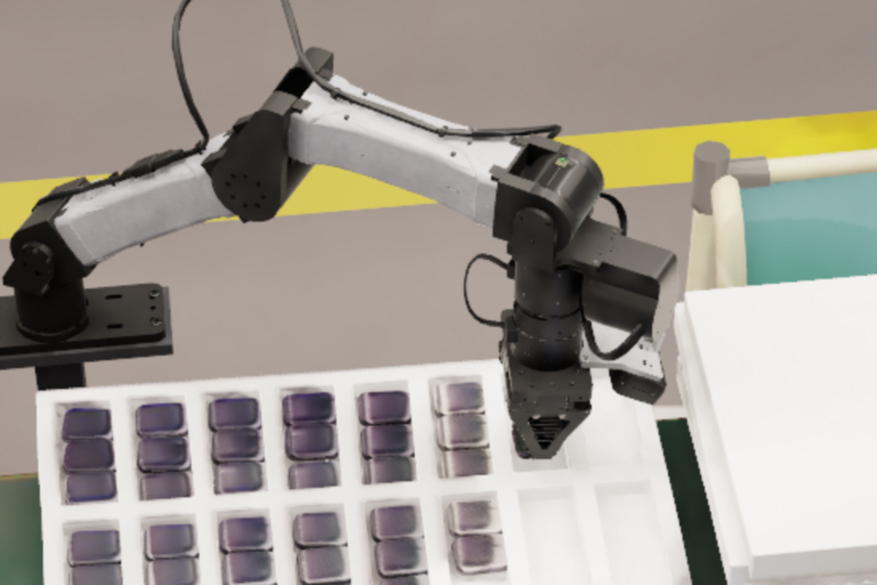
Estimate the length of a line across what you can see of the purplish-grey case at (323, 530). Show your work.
Physical size ≈ 4.4 cm
Opposite edges: (293, 530), (347, 530)
Size in pixels = 347 - 293 = 54 px
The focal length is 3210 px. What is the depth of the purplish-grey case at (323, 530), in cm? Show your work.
Distance = focal length * physical size / size in pixels = 3210 * 4.4 / 54 = 261.6 cm
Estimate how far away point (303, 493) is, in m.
2.629
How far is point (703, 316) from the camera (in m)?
2.649
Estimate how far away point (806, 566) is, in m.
2.453
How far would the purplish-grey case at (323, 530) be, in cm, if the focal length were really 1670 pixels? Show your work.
Distance = focal length * physical size / size in pixels = 1670 * 4.4 / 54 = 136.1 cm
